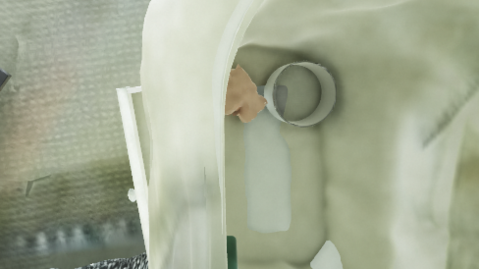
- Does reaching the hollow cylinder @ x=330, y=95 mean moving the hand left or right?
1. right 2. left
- 1
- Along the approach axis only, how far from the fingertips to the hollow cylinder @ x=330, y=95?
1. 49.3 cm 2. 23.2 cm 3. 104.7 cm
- 2
